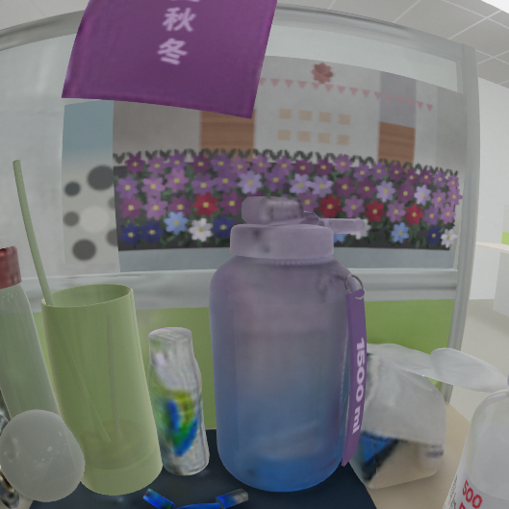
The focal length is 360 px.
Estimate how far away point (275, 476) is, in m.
0.256
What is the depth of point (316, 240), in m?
0.235
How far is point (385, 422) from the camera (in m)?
0.261
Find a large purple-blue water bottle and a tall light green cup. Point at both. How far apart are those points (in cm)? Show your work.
Large purple-blue water bottle: at (302, 311), depth ≈ 22.3 cm
Tall light green cup: at (124, 420), depth ≈ 23.9 cm
Offset in the image plane ≈ 15.4 cm
Depth offset = 23.9 − 22.3 = 1.6 cm
Total distance = √(offset in the image plane² + depth offset²) = √(15.4² + 1.6²) = 15.5 cm
